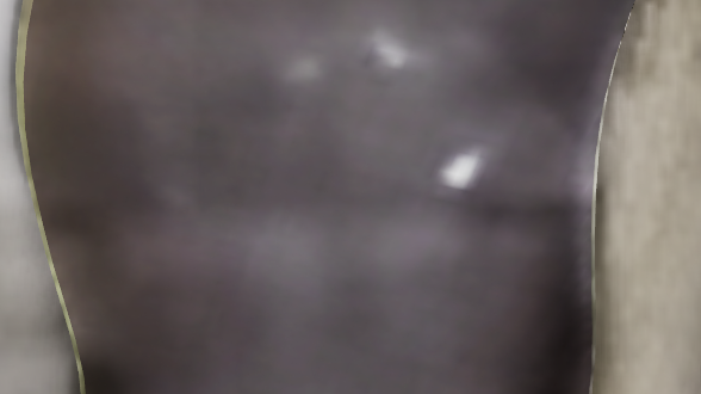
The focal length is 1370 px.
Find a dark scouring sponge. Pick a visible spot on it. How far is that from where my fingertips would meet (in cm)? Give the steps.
Where the fingertips would meet: at (301, 322), depth ≈ 14.6 cm
Dark scouring sponge: at (429, 139), depth ≈ 16.4 cm
Forward = object depth - fingertip depth = 16.4 - 14.6 = 1.8 cm
Right of the fingertips ≈ 1.6 cm
Down from the fingertips ≈ -2.0 cm
Distance = √(forward² + right² + down²) = √(1.8² + 1.6² + (-2.0)²) = 3.1 cm
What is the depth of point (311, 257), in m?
0.173
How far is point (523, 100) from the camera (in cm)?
16.2
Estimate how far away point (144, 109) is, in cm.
16.0
